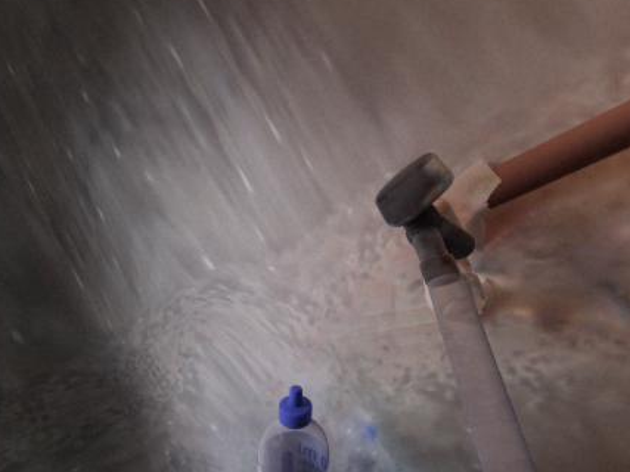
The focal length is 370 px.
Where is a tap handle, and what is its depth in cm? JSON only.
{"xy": [409, 204], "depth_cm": 17.5}
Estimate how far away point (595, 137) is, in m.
0.213
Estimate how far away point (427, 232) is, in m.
0.183
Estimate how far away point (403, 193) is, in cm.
17.5
